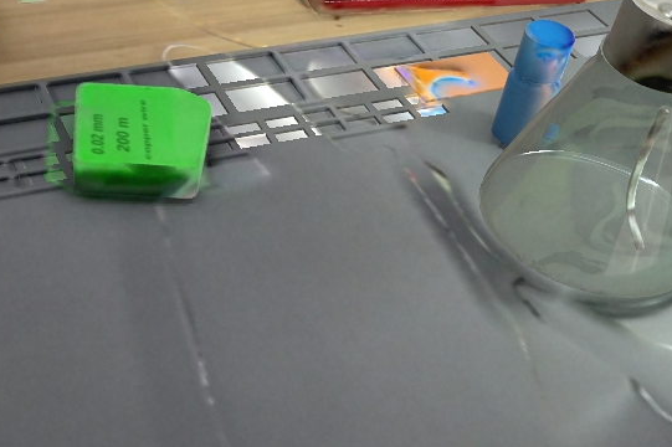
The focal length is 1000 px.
open gripper how much for the green square box @ 170,152 (cm)? Answer in JSON.
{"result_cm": 4.6}
How far away does the glass alcohol dispenser bottle @ 647,153 sit from the point where this was shot (cm)? Answer in JSON.
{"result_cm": 30.9}
From the camera, how far is the green square box @ 170,152 (cm)? Answer in JSON.
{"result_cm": 34.4}
